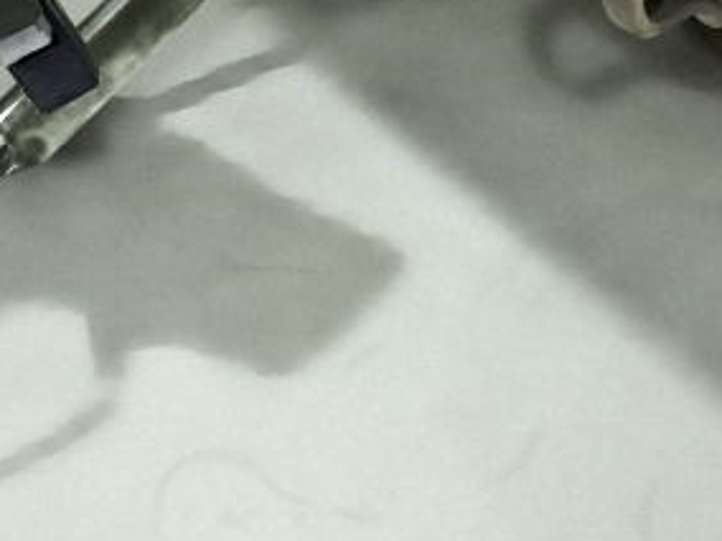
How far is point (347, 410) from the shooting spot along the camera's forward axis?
0.372 meters

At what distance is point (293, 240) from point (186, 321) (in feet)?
0.177

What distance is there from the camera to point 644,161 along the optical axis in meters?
0.486

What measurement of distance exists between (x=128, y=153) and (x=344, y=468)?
163 mm

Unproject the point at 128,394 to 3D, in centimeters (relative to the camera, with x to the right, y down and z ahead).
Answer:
(-6.7, 3.6, 36.8)

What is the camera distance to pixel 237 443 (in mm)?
358

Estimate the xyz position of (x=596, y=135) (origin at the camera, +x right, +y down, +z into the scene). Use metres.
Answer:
(0.087, -0.049, 0.496)

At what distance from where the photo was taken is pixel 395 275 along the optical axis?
0.422 meters

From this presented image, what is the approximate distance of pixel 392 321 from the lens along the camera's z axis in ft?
1.326

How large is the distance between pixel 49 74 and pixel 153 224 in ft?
0.225

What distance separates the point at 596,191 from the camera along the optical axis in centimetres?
46.8

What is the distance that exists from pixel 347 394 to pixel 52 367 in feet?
0.287

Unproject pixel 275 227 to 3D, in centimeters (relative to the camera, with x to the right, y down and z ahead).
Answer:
(-2.9, -1.4, 43.5)

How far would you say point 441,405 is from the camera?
37.8 cm

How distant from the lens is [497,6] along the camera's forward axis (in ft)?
1.857

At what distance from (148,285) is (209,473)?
3.20 inches

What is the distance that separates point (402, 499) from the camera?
349 mm
